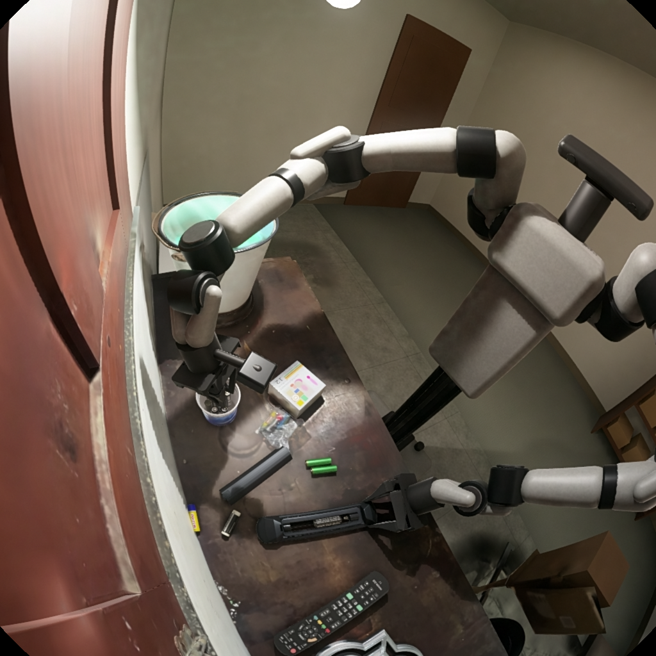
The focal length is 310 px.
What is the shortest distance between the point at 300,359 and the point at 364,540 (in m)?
0.41

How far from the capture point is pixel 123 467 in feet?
0.63

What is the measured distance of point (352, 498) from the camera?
516 millimetres

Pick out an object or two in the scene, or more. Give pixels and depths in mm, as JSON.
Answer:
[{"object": "black remote control", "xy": [380, 585], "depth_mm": 389}, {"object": "black battery cover", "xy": [259, 473], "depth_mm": 495}, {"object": "silver wall clock", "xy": [376, 636], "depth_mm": 331}, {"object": "white printed box", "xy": [298, 391], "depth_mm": 593}]

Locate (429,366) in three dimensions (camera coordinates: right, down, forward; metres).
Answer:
(0.633, 0.238, 1.826)

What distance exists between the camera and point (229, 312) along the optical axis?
0.69 metres

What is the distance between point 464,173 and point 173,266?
90.4 centimetres

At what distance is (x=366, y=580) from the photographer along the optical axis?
392mm

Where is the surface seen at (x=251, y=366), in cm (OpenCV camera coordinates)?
(-9.8, 4.9, 38.1)

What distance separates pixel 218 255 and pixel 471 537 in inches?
63.89

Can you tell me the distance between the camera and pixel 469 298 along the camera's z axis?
21.77 inches

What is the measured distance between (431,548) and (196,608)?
46.1cm

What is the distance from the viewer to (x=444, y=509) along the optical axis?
4.067 ft

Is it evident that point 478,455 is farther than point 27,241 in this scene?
Yes

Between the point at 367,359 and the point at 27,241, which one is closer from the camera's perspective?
the point at 27,241

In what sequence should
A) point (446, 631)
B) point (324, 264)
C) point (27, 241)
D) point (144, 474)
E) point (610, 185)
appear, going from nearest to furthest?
point (27, 241), point (144, 474), point (610, 185), point (446, 631), point (324, 264)

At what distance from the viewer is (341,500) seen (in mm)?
509

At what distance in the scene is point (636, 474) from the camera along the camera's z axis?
212mm
